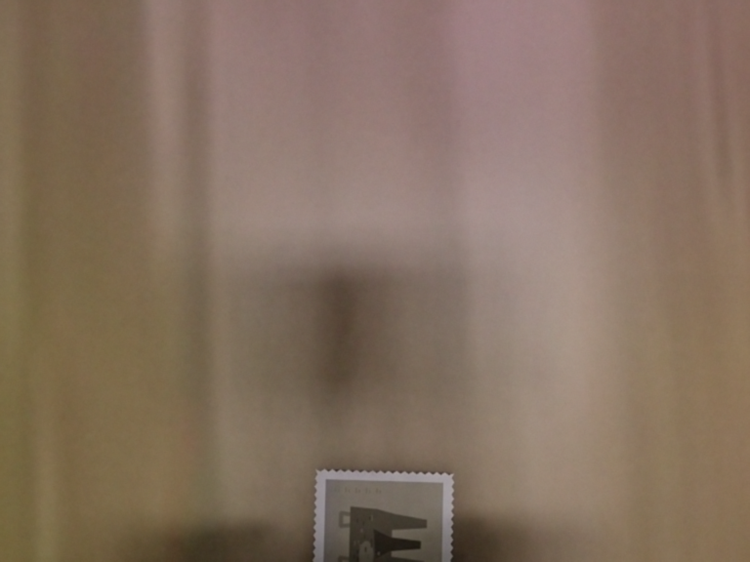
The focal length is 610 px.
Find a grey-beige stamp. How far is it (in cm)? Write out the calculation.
Pixel: (371, 504)
Endpoints: (316, 515), (451, 518)
Span in pixels = sqrt((451 - 316)^2 + (518 - 515)^2) = 135 px
Actual span ≈ 2.9 cm
Distance from the camera = focal length * actual span / span in pixels = 610 * 2.9 / 135 = 13.1 cm
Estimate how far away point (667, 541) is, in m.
0.132
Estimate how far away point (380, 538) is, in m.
0.131
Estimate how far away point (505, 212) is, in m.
0.136
